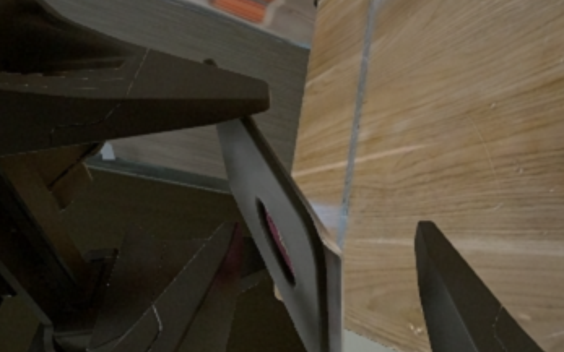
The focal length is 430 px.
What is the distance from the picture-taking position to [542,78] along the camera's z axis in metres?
0.331

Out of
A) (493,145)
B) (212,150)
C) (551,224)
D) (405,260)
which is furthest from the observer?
(212,150)

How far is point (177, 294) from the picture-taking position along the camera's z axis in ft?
0.332

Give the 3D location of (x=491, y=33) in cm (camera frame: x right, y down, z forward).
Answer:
(19.9, -13.6, 39.5)

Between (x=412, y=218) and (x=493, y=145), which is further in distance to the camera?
(x=412, y=218)

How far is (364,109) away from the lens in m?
0.595

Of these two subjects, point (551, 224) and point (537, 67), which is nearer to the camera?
point (551, 224)

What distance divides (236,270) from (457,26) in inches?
16.56

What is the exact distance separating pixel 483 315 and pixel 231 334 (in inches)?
77.99

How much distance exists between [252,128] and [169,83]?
0.93 inches

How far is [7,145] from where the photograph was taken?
0.103 metres

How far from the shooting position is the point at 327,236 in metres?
0.092

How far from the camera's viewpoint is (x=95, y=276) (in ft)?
0.584

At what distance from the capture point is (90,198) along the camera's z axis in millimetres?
1803

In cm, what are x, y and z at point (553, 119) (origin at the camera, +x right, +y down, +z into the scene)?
(20.9, -4.4, 31.4)

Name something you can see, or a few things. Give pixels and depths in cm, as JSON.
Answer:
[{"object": "black keycard holder", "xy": [314, 294], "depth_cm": 9.8}]

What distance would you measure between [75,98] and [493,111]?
1.184 ft

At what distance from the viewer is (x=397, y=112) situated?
51.8 centimetres
